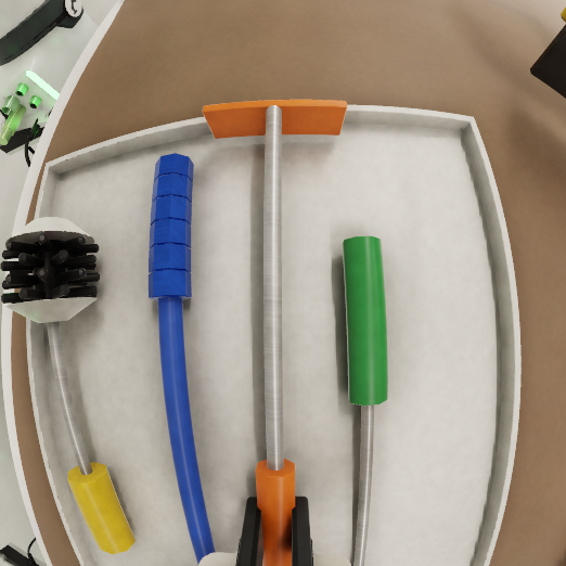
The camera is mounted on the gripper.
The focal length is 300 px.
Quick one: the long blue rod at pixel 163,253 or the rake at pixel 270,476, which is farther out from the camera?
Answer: long blue rod
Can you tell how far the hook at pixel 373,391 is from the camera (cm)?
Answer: 9.7
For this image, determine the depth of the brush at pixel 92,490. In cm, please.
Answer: 8.9
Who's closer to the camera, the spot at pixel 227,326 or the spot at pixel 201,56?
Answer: spot at pixel 227,326
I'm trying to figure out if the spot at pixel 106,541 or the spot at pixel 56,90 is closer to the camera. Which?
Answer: spot at pixel 106,541
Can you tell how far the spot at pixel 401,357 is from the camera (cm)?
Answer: 11.2
